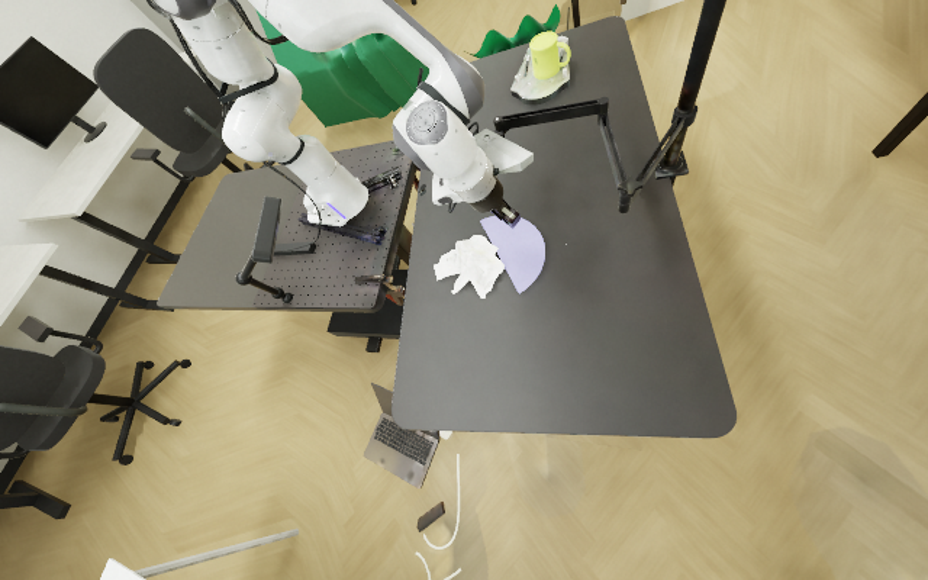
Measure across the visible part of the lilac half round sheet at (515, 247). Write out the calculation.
Actual span ~ 12.2 cm
Endpoints: (498, 257), (540, 235)
Span in the image = sqrt((540 - 498)**2 + (257 - 235)**2) = 47 px
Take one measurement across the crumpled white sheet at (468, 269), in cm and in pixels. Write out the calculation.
Actual span ~ 15.6 cm
Endpoints: (453, 288), (491, 243)
Span in the image = sqrt((491 - 453)**2 + (288 - 243)**2) = 59 px
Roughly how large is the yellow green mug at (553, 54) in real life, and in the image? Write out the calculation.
Actual span ~ 11.5 cm
Endpoints: (532, 57), (571, 52)
Span in the image = sqrt((571 - 532)**2 + (57 - 52)**2) = 39 px
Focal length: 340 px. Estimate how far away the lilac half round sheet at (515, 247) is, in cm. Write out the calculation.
Distance from the camera = focal length * actual span / span in the image = 340 * 12.2 / 47 = 88.3 cm
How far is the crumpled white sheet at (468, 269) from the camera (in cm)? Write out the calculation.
Distance from the camera = focal length * actual span / span in the image = 340 * 15.6 / 59 = 89.9 cm
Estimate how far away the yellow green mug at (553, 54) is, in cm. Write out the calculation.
Distance from the camera = focal length * actual span / span in the image = 340 * 11.5 / 39 = 100.3 cm
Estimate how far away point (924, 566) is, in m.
0.91
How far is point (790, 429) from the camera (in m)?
1.11
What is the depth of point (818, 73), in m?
1.60
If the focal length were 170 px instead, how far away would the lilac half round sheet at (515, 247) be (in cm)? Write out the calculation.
Distance from the camera = focal length * actual span / span in the image = 170 * 12.2 / 47 = 44.1 cm
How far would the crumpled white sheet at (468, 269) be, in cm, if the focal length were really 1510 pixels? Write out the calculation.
Distance from the camera = focal length * actual span / span in the image = 1510 * 15.6 / 59 = 399.3 cm
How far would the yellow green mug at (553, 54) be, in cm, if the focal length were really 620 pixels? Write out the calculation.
Distance from the camera = focal length * actual span / span in the image = 620 * 11.5 / 39 = 182.8 cm
